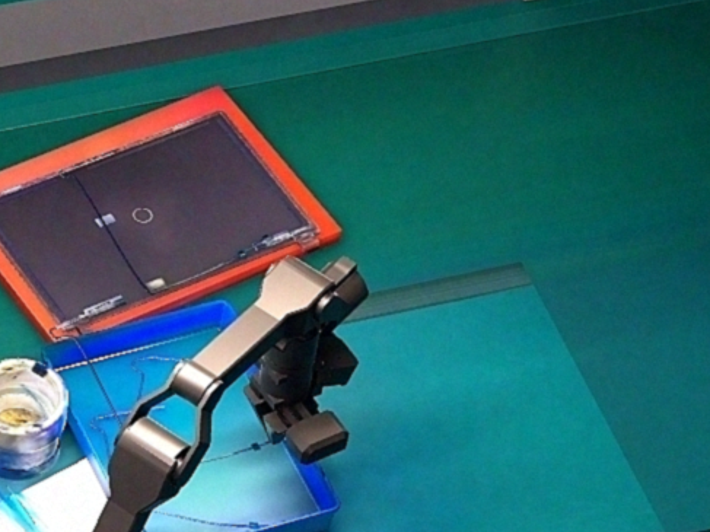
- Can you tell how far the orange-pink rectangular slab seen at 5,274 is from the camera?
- 4.72 metres
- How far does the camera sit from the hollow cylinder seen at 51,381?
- 4.53 metres
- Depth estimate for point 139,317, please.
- 4.71 metres
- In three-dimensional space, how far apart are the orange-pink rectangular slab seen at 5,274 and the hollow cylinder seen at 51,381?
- 0.24 metres
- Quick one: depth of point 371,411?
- 4.67 metres
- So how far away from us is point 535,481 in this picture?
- 4.64 metres
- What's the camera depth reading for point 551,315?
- 4.81 metres
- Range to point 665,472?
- 4.67 metres
